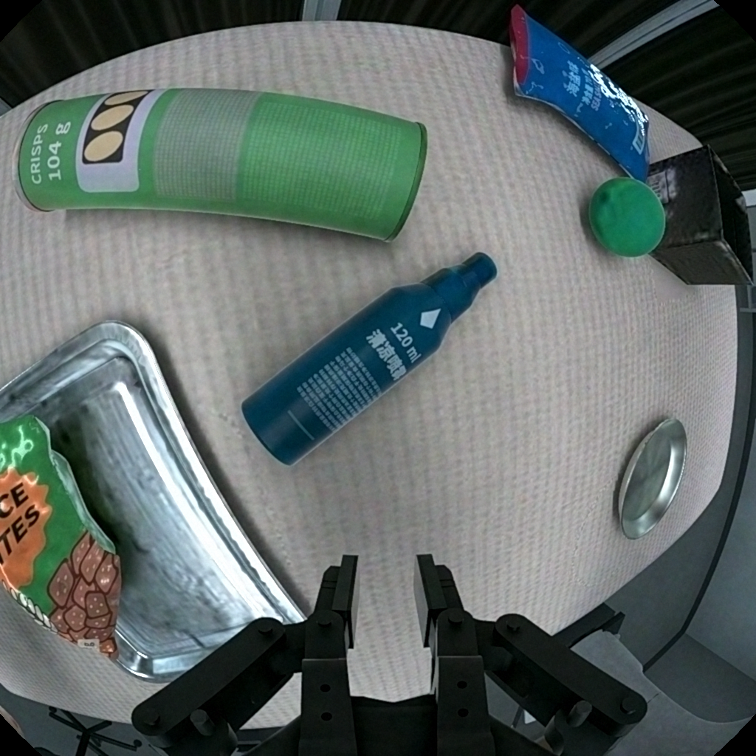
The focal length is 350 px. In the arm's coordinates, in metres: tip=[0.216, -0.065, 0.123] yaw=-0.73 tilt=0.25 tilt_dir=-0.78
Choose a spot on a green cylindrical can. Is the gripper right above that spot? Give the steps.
Green cylindrical can: pixel (299, 141)
Going straight down, the gripper lands at: (350, 496)
Error right in the picture ≈ -0.032 m
Error up in the picture ≈ 0.181 m
Picture right, in the arm's axes = (cos(yaw), sin(yaw)) = (cos(-0.73), sin(-0.73)) = (0.745, -0.667)
Picture up, in the arm's axes = (-sin(yaw), cos(yaw)) = (0.667, 0.745)
Move = error right × picture right + error up × picture up = -0.032 × (0.745, -0.667) + 0.181 × (0.667, 0.745) = (0.097, 0.156) m
New position = tip + move = (0.216, -0.065) + (0.097, 0.156) = (0.313, 0.091) m
Length of the move = √(0.097² + 0.156²) = 0.184 m
Lined up (within 0.02 m)? 0.184 ≥ 0.02, so no
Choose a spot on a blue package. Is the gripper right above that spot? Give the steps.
Blue package: pixel (607, 114)
Going straight down, the gripper lands at: (350, 496)
Error right in the picture ≈ 0.200 m
Error up in the picture ≈ 0.291 m
Picture right, in the arm's axes = (cos(yaw), sin(yaw)) = (cos(-0.73), sin(-0.73)) = (0.745, -0.667)
Picture up, in the arm's axes = (-sin(yaw), cos(yaw)) = (0.667, 0.745)
Move = error right × picture right + error up × picture up = 0.200 × (0.745, -0.667) + 0.291 × (0.667, 0.745) = (0.343, 0.083) m
New position = tip + move = (0.216, -0.065) + (0.343, 0.083) = (0.559, 0.018) m
Length of the move = √(0.343² + 0.083²) = 0.353 m
Lined up (within 0.02 m)? 0.353 ≥ 0.02, so no
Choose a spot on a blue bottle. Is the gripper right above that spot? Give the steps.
Blue bottle: pixel (289, 396)
Going straight down, the gripper lands at: (350, 496)
Error right in the picture ≈ -0.034 m
Error up in the picture ≈ 0.072 m
Picture right, in the arm's axes = (cos(yaw), sin(yaw)) = (cos(-0.73), sin(-0.73)) = (0.745, -0.667)
Picture up, in the arm's axes = (-sin(yaw), cos(yaw)) = (0.667, 0.745)
Move = error right × picture right + error up × picture up = -0.034 × (0.745, -0.667) + 0.072 × (0.667, 0.745) = (0.023, 0.076) m
New position = tip + move = (0.216, -0.065) + (0.023, 0.076) = (0.239, 0.011) m
Length of the move = √(0.023² + 0.076²) = 0.079 m
Lined up (within 0.02 m)? 0.079 ≥ 0.02, so no
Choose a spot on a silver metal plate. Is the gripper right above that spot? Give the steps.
Silver metal plate: pixel (653, 487)
Going straight down, the gripper lands at: (350, 496)
Error right in the picture ≈ 0.348 m
Error up in the picture ≈ -0.065 m (as if seen from straight overhead; perspective puts the point's pixel above the landing spot)
Picture right, in the arm's axes = (cos(yaw), sin(yaw)) = (cos(-0.73), sin(-0.73)) = (0.745, -0.667)
Picture up, in the arm's axes = (-sin(yaw), cos(yaw)) = (0.667, 0.745)
Move = error right × picture right + error up × picture up = 0.348 × (0.745, -0.667) + (-0.065) × (0.667, 0.745) = (0.216, -0.281) m
New position = tip + move = (0.216, -0.065) + (0.216, -0.281) = (0.432, -0.346) m
Length of the move = √(0.216² + (-0.281)²) = 0.354 m
Lined up (within 0.02 m)? 0.354 ≥ 0.02, so no
